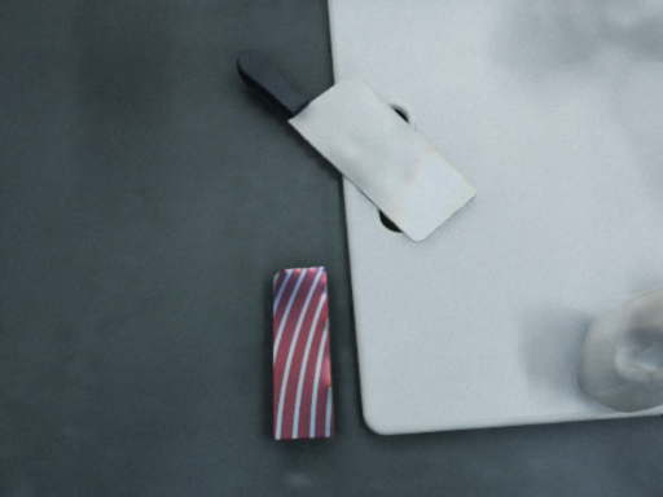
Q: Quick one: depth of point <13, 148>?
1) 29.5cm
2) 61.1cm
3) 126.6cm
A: 1) 29.5cm
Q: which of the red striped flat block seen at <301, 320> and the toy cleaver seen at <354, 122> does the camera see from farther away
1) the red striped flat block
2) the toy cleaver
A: 2) the toy cleaver
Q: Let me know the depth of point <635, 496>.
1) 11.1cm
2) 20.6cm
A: 2) 20.6cm
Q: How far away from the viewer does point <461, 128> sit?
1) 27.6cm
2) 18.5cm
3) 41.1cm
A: 1) 27.6cm
